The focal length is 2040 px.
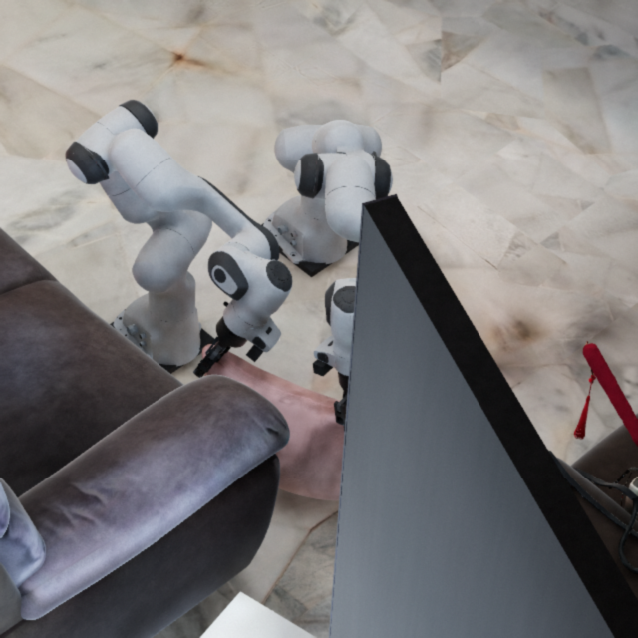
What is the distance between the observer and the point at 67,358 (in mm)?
4220

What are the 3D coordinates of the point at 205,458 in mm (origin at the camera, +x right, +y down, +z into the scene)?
(-218, 267, 3924)

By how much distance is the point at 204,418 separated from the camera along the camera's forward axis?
3.98m

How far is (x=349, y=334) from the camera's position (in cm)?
418.5

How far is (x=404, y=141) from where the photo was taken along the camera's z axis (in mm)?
5433

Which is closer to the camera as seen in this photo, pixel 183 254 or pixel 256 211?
pixel 183 254

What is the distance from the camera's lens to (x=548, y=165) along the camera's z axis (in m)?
5.40

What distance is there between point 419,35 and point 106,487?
2.27 m

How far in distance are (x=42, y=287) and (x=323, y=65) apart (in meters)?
1.50

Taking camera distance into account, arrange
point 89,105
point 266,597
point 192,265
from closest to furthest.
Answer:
1. point 266,597
2. point 192,265
3. point 89,105

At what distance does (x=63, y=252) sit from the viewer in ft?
16.66

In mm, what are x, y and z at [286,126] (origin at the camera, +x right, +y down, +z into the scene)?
(-86, -514, 5443)

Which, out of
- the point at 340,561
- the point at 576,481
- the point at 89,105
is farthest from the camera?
the point at 89,105

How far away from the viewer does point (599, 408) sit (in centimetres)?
484.7

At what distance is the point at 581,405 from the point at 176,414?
1236mm

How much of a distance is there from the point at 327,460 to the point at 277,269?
1.479 ft

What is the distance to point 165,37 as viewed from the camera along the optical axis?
18.556 ft

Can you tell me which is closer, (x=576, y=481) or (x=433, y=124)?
(x=576, y=481)

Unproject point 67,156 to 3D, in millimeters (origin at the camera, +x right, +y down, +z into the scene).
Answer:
(-540, -350, 4377)

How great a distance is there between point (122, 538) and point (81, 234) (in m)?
1.46

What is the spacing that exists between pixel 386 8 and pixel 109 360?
194.3cm

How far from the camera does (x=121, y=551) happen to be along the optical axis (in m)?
3.81

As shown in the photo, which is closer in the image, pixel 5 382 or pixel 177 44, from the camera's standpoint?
pixel 5 382
